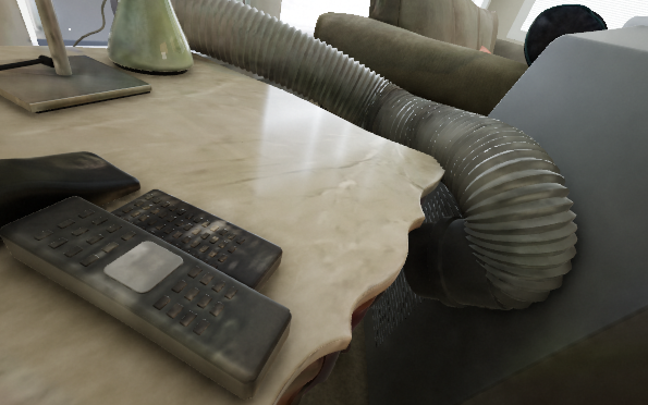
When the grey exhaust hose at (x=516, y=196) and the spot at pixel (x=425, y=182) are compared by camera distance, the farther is the spot at pixel (x=425, y=182).
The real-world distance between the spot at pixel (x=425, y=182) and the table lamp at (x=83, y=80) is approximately 49.3 centimetres.
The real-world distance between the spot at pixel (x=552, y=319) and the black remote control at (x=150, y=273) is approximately 43.5 centimetres.
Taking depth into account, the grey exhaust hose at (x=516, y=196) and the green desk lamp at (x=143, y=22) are 60.2 centimetres apart.
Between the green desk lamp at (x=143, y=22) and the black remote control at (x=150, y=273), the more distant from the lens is the green desk lamp.
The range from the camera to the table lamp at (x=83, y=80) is 40.2 centimetres.
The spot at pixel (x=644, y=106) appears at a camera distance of 34.7 centimetres.
